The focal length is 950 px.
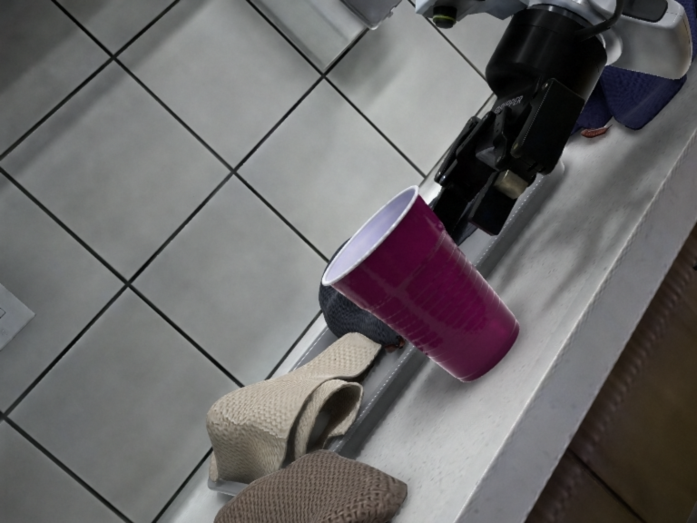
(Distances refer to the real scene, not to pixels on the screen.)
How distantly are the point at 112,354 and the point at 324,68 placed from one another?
488mm

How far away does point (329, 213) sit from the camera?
124.6cm

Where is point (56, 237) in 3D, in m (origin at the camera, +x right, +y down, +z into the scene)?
(-0.335, -0.028, 1.084)

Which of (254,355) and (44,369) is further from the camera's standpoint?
(254,355)

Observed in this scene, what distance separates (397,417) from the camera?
70.4cm

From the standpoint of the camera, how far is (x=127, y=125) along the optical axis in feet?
3.781

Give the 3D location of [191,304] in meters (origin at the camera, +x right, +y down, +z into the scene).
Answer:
(-0.188, 0.052, 1.135)

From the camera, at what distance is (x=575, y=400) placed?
568 mm

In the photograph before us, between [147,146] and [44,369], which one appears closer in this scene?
[44,369]

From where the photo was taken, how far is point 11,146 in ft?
3.566

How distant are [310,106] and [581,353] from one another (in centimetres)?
76.7

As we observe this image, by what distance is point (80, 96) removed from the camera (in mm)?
1135

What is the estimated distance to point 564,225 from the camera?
734mm

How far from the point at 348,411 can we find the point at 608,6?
361 millimetres

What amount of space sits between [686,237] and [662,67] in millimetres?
121

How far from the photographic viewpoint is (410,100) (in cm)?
134.7

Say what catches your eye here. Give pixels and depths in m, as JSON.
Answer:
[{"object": "cream towel", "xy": [280, 405], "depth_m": 0.791}, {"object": "magenta plastic cup", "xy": [447, 327], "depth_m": 0.619}]

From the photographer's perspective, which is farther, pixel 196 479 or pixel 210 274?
pixel 210 274
